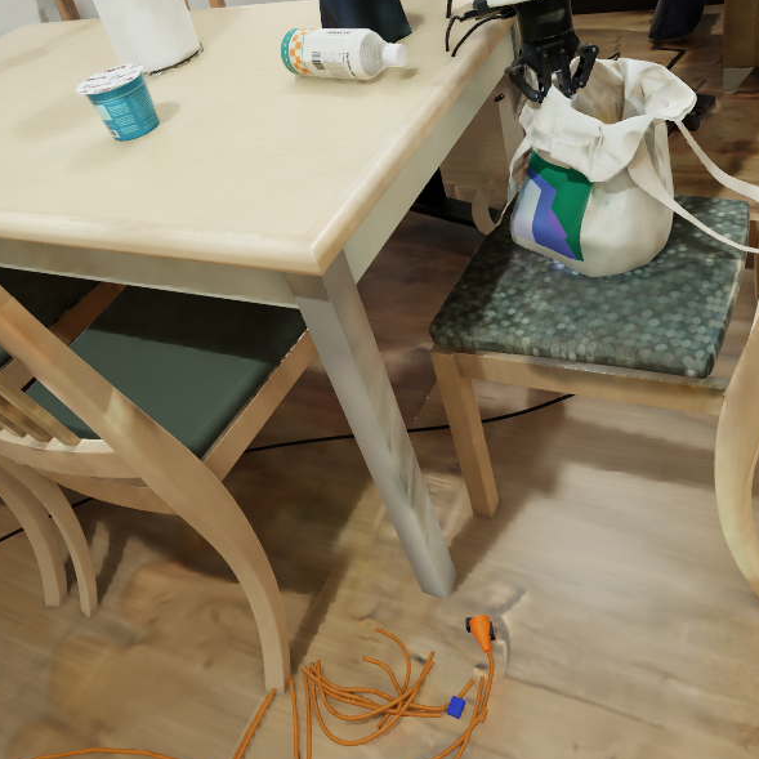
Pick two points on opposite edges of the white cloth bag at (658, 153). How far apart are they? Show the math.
Real size ~ 30.3 cm
Opposite edges: (609, 275), (686, 86)
Size in the image = sqrt((686 - 609)**2 + (275 - 86)**2) = 204 px
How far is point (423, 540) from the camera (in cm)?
108.6
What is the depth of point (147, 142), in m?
1.02
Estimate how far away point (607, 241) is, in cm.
99.6
